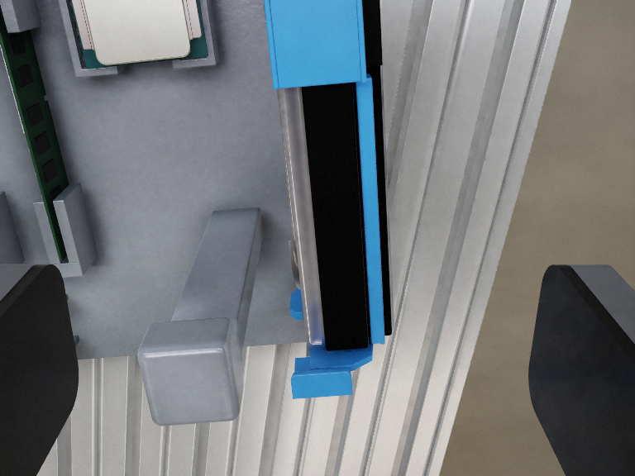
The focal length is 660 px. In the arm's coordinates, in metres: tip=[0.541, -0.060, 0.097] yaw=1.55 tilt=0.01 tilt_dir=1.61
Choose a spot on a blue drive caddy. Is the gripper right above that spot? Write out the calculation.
Blue drive caddy: at (342, 47)
Spot straight below the gripper: (307, 164)
Error right in the image ≈ 0.008 m
Error up in the image ≈ 0.027 m
Image right, in the arm's axes = (cos(yaw), sin(yaw)) = (cos(1.55), sin(1.55)) = (0.021, 1.000)
Image up, in the arm's axes = (-sin(yaw), cos(yaw)) = (-1.000, 0.021)
Move = error right × image right + error up × image up = 0.008 × (0.021, 1.000) + 0.027 × (-1.000, 0.021) = (-0.027, 0.009) m
Goal = tip + move = (0.541, -0.060) + (-0.027, 0.009) = (0.514, -0.051) m
Distance to move = √((-0.027)² + 0.009²) = 0.028 m
Lined up (within 0.02 m)? 0.028 ≥ 0.02, so no
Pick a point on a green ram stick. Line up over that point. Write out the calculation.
Green ram stick: at (50, 160)
Spot straight below the gripper: (307, 164)
Error right in the image ≈ -0.117 m
Error up in the image ≈ -0.041 m
Image right, in the arm's axes = (cos(yaw), sin(yaw)) = (cos(1.55), sin(1.55)) = (0.021, 1.000)
Image up, in the arm's axes = (-sin(yaw), cos(yaw)) = (-1.000, 0.021)
Move = error right × image right + error up × image up = -0.117 × (0.021, 1.000) + (-0.041) × (-1.000, 0.021) = (0.039, -0.118) m
Goal = tip + move = (0.541, -0.060) + (0.039, -0.118) = (0.580, -0.178) m
Distance to move = √(0.039² + (-0.118)²) = 0.124 m
Lined up to begin with (within 0.02 m)? 0.124 ≥ 0.02, so no
